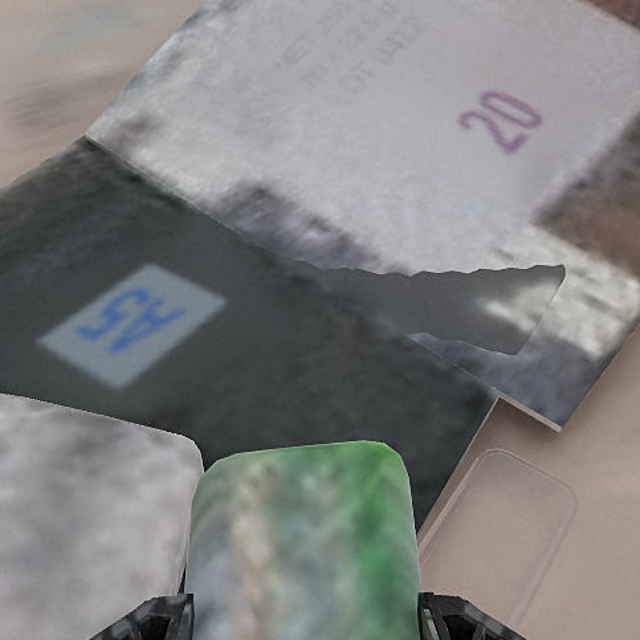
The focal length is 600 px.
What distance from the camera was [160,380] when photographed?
170mm

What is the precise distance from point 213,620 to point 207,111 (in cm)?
22.4

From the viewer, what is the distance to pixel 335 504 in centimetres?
7.5

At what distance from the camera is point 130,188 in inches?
9.04

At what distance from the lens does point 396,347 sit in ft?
0.591

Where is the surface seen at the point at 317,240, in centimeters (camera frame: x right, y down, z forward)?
(-0.1, -2.7, 21.1)

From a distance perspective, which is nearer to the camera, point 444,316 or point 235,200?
point 444,316

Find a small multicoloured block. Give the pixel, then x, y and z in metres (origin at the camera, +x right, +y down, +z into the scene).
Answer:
(317,631), at (0.000, 0.035, 0.065)

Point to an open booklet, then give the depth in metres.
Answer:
(333, 102), 0.255 metres

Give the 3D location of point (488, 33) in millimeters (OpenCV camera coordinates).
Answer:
(72, -122, 275)

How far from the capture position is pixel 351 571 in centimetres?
6.9

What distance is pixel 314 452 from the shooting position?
0.262 feet

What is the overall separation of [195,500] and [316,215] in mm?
156

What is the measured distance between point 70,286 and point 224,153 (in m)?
0.083

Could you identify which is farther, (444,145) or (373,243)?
(444,145)

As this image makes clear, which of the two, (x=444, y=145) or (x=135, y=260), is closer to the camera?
(x=135, y=260)

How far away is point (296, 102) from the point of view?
0.255 m

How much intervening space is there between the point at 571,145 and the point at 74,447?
0.692ft

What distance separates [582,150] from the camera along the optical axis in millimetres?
241
